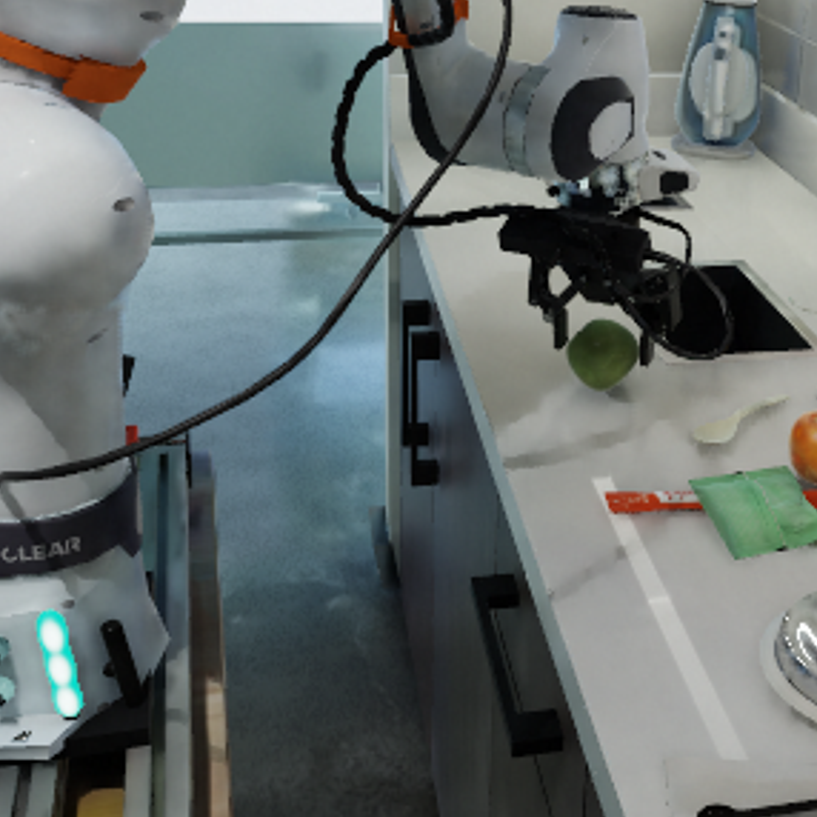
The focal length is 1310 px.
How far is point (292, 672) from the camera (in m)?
2.186
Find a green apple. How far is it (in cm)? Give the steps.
Position in the image: (595, 358)
Endpoints: (577, 378), (626, 328)
Span in pixels = √((626 - 577)² + (378 - 328)²) = 70 px
True span ≈ 6.8 cm
Depth = focal length · true span / span in pixels = 1310 · 6.8 / 70 = 127.3 cm
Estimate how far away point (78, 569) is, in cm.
79.3
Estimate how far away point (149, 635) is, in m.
0.858
